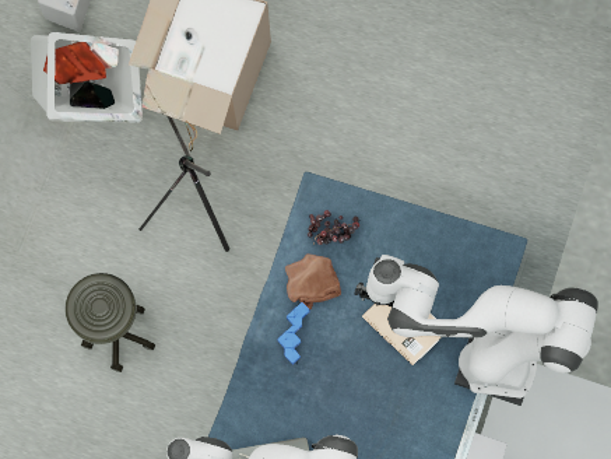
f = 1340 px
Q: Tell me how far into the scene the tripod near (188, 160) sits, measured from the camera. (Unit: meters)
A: 4.49
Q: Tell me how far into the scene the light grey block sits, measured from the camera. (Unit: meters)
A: 5.12
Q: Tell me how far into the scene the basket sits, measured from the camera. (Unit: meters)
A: 5.14
